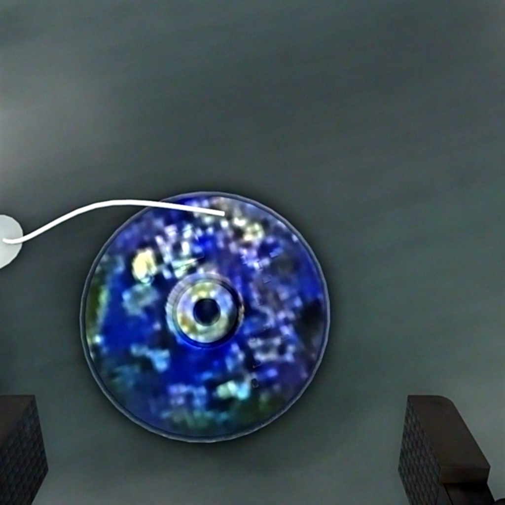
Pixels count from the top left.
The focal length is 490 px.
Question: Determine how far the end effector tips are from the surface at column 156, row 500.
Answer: 6.0 cm

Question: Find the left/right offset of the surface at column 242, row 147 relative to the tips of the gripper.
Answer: 0.3 cm to the right

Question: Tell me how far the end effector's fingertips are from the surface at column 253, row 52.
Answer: 12.8 cm

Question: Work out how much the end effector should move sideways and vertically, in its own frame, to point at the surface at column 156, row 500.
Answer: 2.1 cm to the left, 4.7 cm down

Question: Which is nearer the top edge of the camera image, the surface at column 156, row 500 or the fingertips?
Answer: the fingertips

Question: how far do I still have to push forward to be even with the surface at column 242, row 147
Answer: 8.8 cm

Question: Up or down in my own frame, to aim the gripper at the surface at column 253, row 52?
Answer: up

